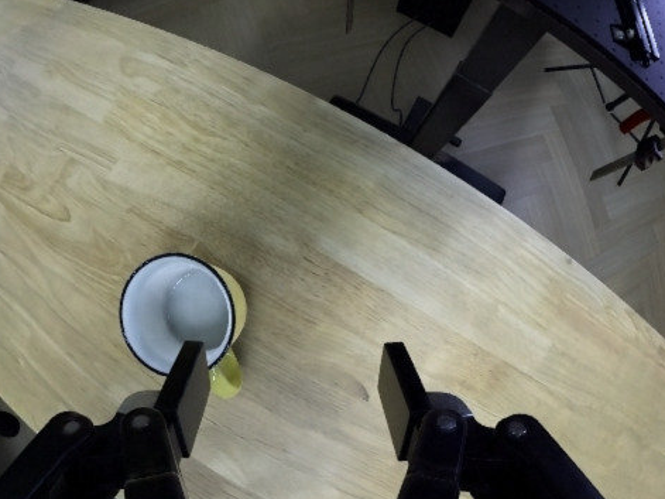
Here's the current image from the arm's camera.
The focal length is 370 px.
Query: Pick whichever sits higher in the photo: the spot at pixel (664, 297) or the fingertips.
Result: The spot at pixel (664, 297).
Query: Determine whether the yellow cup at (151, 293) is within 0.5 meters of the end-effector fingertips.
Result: Yes.
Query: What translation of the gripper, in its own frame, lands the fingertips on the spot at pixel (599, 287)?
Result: Right by 0.352 meters, down by 0.074 meters, forward by 0.191 meters.
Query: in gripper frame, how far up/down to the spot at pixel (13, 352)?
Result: Down by 0.159 meters.
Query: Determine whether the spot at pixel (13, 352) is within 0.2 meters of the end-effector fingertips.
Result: No.
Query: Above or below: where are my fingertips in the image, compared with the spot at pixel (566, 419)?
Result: Above.
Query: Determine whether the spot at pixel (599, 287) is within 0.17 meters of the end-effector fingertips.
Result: No.
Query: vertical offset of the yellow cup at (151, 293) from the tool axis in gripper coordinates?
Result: Down by 0.058 meters.
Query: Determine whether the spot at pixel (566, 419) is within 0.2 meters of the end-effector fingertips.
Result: No.
